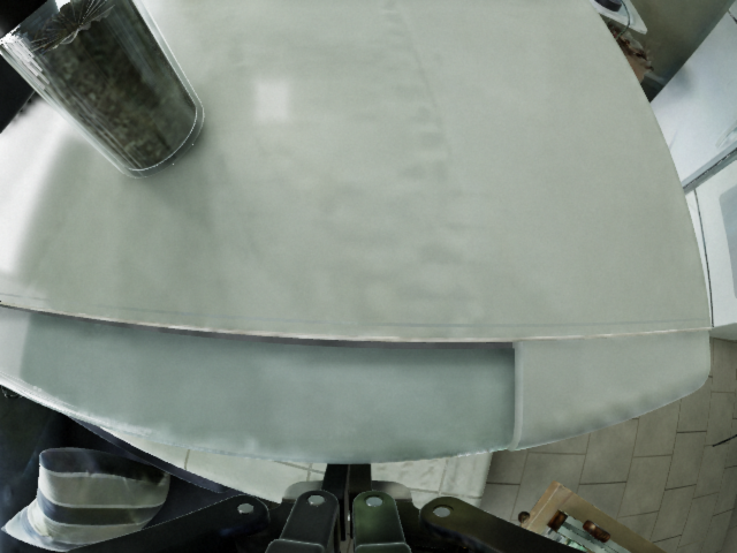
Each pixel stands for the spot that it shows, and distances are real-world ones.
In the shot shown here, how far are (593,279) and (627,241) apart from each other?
2.4 centimetres

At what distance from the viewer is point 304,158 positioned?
0.109m

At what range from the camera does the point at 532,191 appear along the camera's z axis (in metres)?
0.106

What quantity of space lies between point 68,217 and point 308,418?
126mm

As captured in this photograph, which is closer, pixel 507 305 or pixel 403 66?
pixel 507 305

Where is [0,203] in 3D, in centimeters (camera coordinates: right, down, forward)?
(-19.8, -3.9, 11.0)

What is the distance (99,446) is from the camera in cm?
78.5

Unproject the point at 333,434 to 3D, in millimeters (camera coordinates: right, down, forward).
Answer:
(-10, 45, 93)

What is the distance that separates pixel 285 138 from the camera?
4.39 inches

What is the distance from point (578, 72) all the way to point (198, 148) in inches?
6.70

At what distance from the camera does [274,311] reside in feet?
0.314

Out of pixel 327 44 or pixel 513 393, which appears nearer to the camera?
pixel 513 393

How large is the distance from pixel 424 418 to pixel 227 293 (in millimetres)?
68

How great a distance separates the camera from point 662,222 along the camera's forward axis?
105 mm

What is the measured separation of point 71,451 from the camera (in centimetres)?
50.3

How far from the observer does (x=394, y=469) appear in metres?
0.357

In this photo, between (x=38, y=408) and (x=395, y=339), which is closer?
(x=395, y=339)
